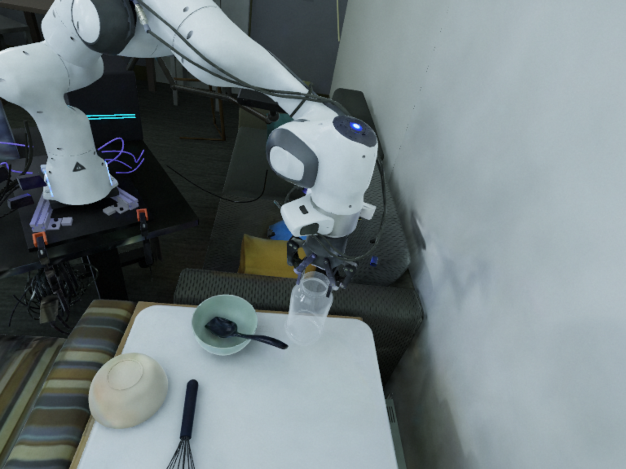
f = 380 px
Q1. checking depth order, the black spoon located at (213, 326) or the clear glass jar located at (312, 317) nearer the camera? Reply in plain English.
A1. The clear glass jar is nearer the lens.

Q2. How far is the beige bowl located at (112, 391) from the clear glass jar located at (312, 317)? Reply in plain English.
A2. The distance is about 40.2 centimeters.

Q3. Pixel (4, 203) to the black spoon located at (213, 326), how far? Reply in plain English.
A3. 71.1 centimeters

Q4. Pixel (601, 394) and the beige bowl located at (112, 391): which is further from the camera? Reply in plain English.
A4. The beige bowl located at (112, 391) lies farther out.

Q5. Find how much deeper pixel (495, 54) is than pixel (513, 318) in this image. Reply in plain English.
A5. Close to 16.6 centimeters.

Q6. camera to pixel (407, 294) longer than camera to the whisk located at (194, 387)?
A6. yes

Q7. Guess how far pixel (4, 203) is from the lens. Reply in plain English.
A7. I'd say 106.5 centimeters.

